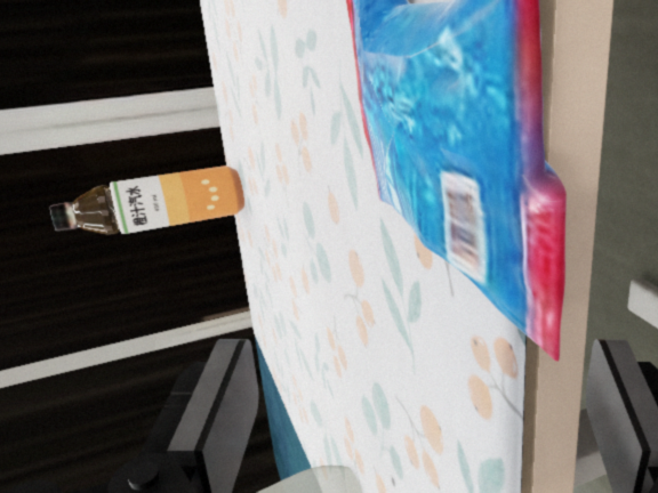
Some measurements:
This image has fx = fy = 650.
Q1. will need to grip the orange drink bottle located at 217,199, how wide is it
A1. Close to 6.2 cm.

Q2. In this picture, how far from the camera is the blue snack bag?
A2. That's 23.1 cm.

Q3. Give me the range from the camera to the orange drink bottle located at 217,199.
A3. 80.0 cm or so.

